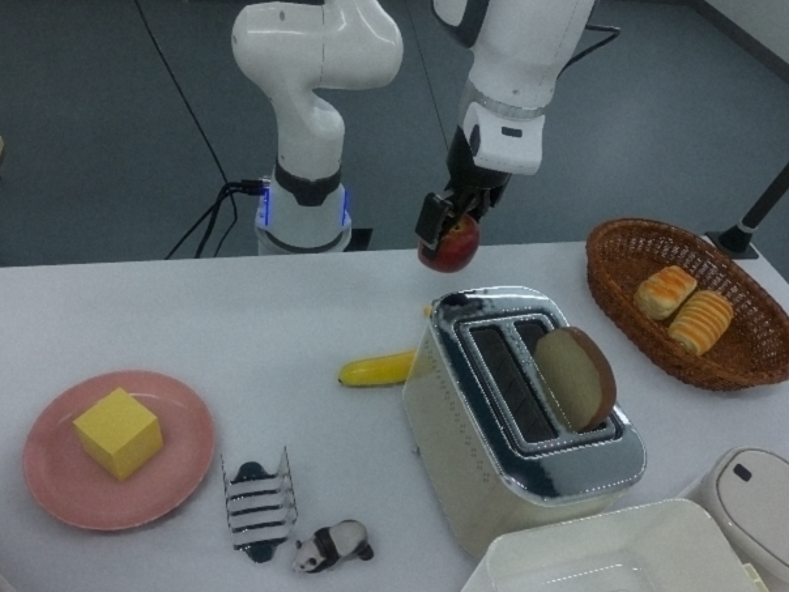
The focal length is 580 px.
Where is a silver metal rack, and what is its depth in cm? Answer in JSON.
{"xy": [244, 473], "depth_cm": 65.8}
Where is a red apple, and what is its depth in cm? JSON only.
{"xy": [456, 242], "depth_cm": 72.5}
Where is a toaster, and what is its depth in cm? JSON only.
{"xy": [483, 481], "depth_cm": 53.9}
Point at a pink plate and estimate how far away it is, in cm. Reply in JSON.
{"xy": [64, 482], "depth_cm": 62.1}
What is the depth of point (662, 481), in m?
0.737
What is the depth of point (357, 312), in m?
0.841
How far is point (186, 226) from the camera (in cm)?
201.6
